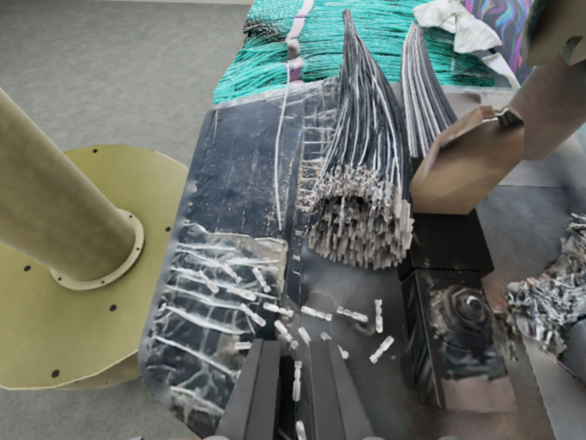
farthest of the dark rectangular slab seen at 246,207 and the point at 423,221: the dark rectangular slab seen at 246,207
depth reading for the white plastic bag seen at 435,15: 31 centimetres
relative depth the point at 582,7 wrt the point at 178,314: -8 centimetres
